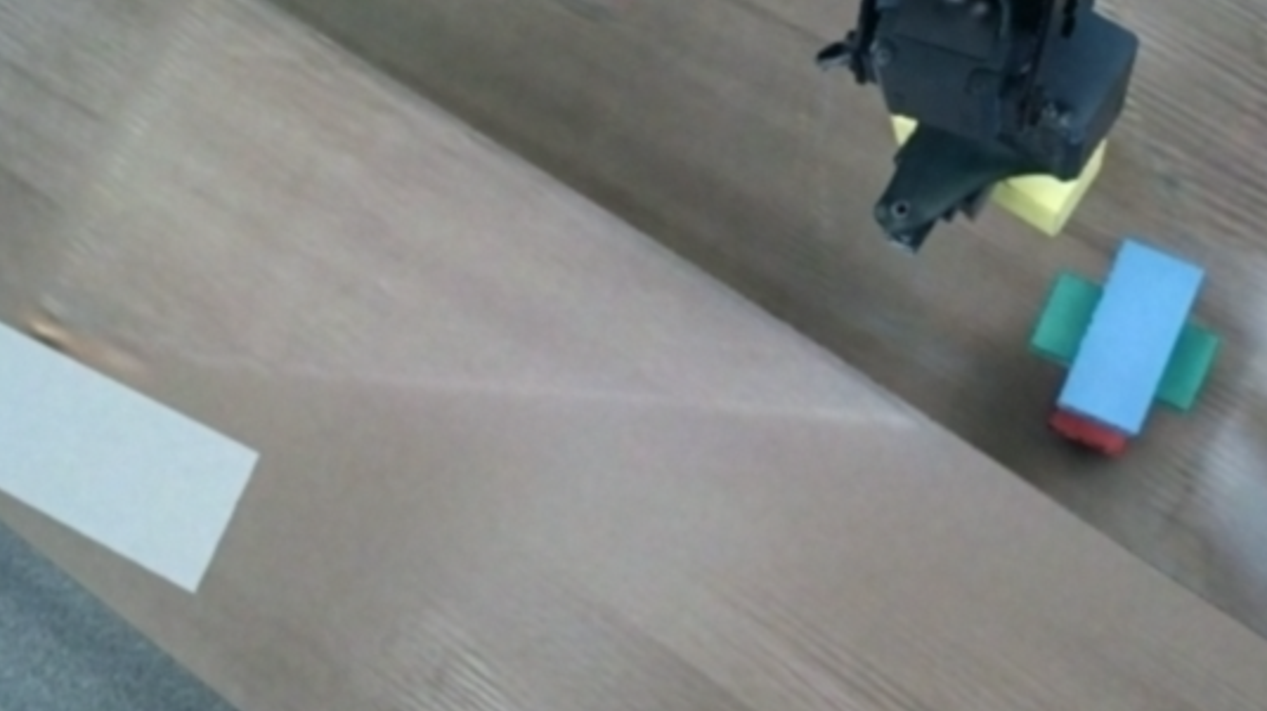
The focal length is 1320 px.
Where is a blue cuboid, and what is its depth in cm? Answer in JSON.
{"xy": [1128, 305], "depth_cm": 44.4}
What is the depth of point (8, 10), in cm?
48.1
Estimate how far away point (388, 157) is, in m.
0.45
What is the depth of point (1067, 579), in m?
0.40
